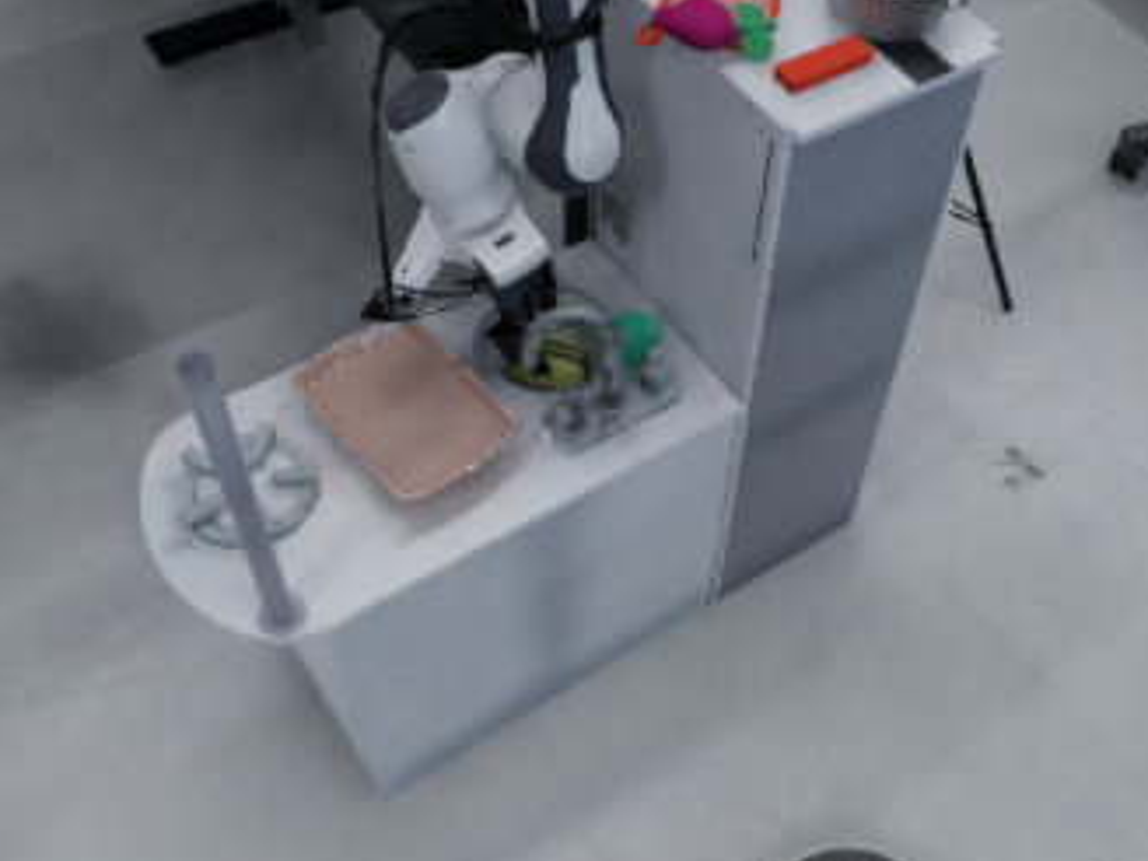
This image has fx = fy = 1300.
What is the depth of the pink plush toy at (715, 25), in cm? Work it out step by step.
True size ≈ 10.9 cm
Edge pixels: (654, 13), (772, 36)
Size in pixels = √((772 - 654)² + (36 - 13)²) = 120 px
Depth = focal length · true size / size in pixels = 1300 · 10.9 / 120 = 118.1 cm
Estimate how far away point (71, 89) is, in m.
2.30
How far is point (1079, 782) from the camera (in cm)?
165.4
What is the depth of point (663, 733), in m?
1.65
